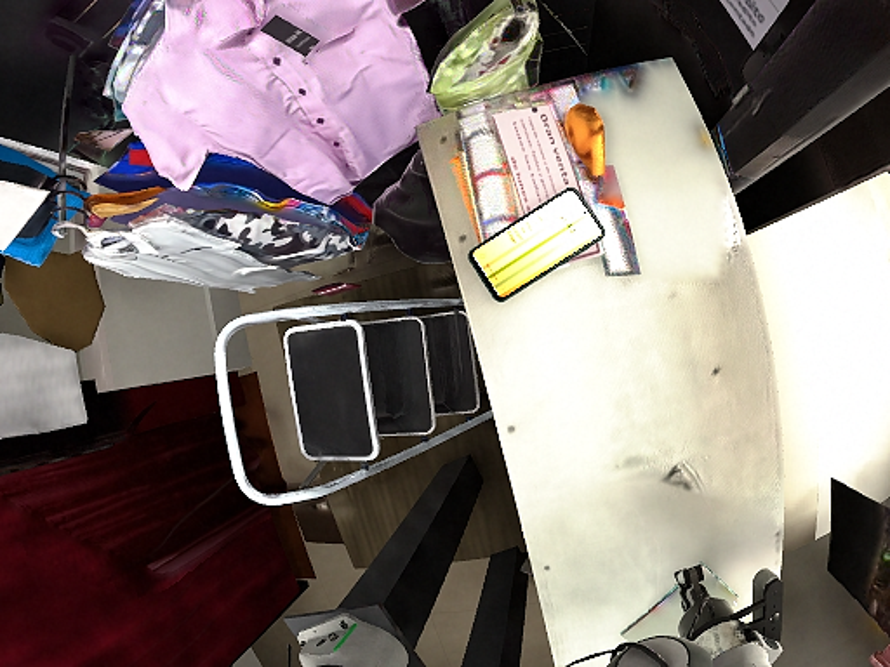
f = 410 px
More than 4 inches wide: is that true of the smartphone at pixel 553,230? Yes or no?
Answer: no
